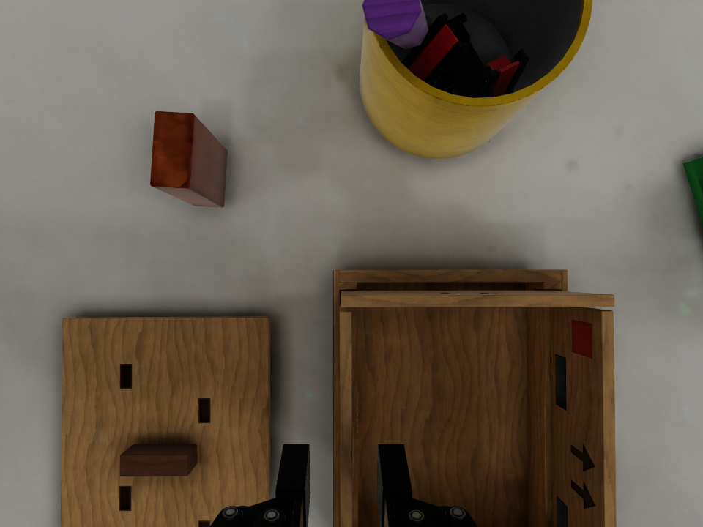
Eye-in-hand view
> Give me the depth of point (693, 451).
25.6 cm.
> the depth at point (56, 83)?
25.6 cm.
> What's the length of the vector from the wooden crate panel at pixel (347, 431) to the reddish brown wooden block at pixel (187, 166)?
11.2 cm.
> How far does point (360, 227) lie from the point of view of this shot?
25.6 cm.
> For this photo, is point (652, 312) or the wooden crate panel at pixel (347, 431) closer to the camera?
The wooden crate panel at pixel (347, 431).
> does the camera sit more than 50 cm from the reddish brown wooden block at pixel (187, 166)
No.
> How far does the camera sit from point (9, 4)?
25.6 cm.
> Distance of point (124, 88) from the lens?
25.6 cm.
